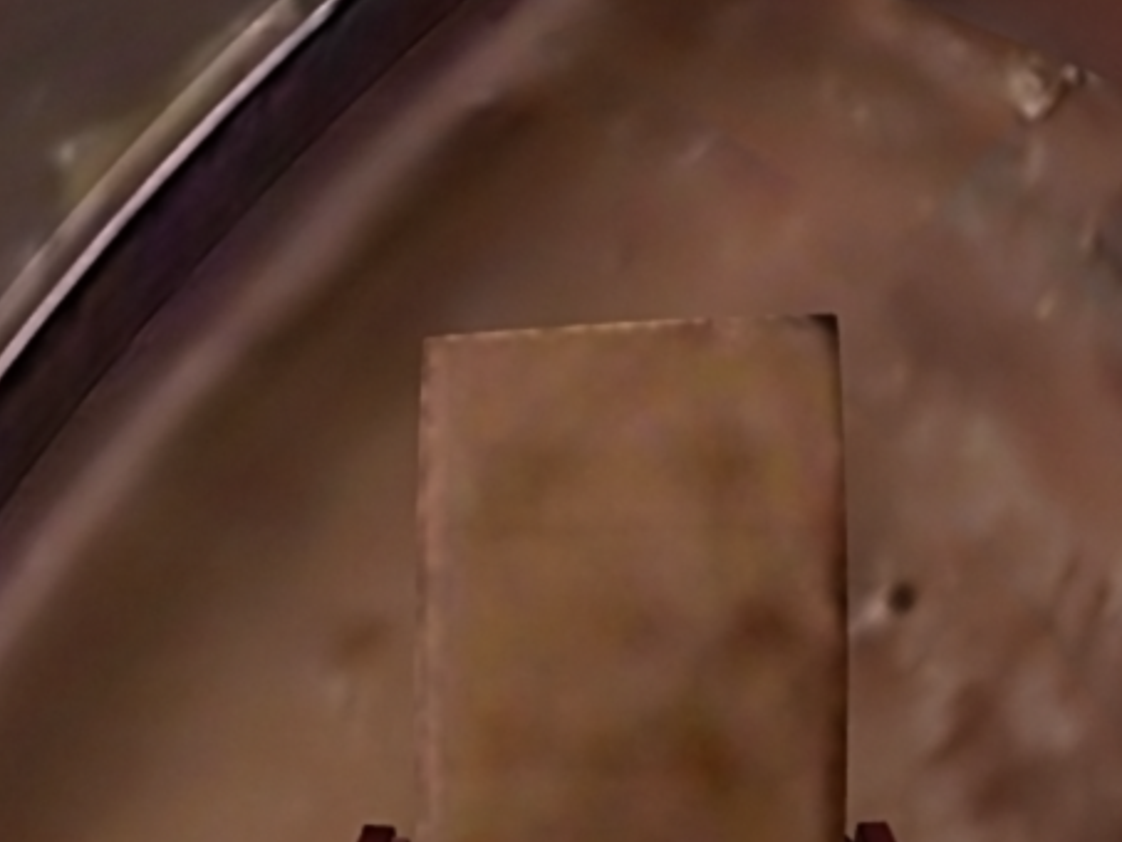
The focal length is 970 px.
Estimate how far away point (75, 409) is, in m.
0.181
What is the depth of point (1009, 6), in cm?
17.6
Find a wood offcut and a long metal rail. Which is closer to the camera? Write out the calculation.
Wood offcut: pixel (665, 761), depth ~ 10.8 cm
Long metal rail: pixel (112, 300), depth ~ 16.6 cm
Depths: 10.8 < 16.6
Closer: wood offcut
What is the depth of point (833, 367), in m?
0.111
